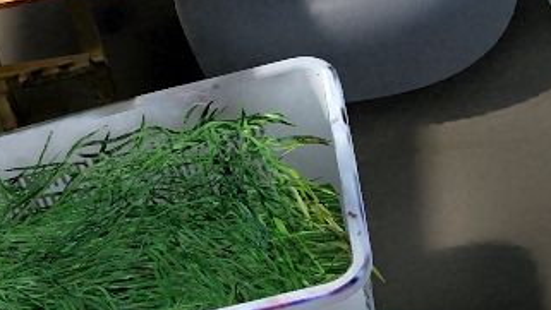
For my depth test, please say which of the surface at (301, 225) and the surface at (43, 36) is the farther object. Reply in plain English.
The more distant is the surface at (43, 36).
In this picture, how far from the camera is the chives seen at (165, 259)? (in feet) No need to be exact. Reply in plain English.
Roughly 15 feet.
Estimate how far from the lens the surface at (299, 220) is. (in feet) No need to be exact. Reply in plain English.
15 feet or so.
